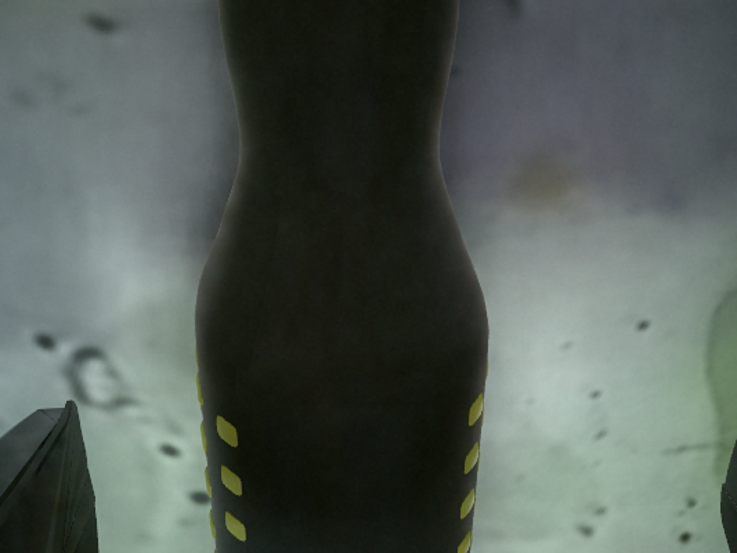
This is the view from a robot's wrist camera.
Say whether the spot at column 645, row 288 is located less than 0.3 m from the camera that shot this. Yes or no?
yes
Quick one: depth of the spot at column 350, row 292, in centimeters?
around 8.3 cm
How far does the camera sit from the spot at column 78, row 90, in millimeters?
around 94 mm
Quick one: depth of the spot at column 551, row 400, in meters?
around 0.126 m
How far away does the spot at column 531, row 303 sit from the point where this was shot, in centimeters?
around 11.8 cm
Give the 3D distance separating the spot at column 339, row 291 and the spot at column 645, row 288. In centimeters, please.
around 5.0 cm
